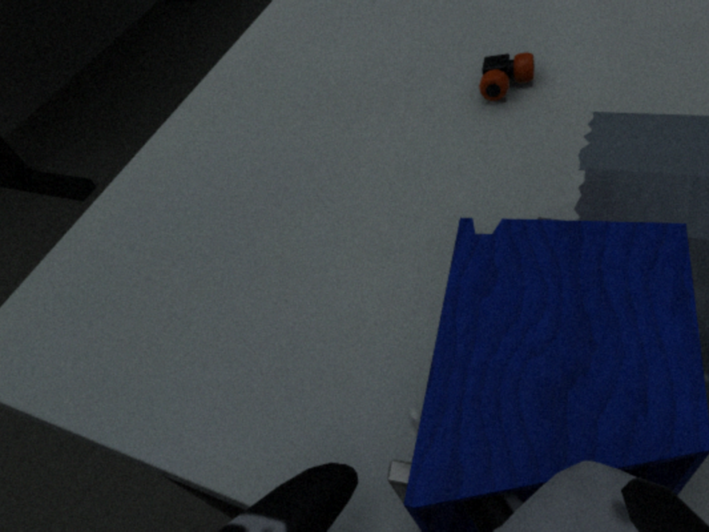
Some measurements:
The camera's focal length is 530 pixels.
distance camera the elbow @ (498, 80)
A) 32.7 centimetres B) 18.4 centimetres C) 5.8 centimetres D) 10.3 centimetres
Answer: A)
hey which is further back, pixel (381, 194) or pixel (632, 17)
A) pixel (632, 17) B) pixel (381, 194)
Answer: A)
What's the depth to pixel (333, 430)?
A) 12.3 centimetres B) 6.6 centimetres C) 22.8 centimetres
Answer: C)
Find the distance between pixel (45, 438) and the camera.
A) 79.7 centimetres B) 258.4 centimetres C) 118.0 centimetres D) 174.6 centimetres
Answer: C)
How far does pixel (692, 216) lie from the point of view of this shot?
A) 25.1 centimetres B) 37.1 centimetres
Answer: A)
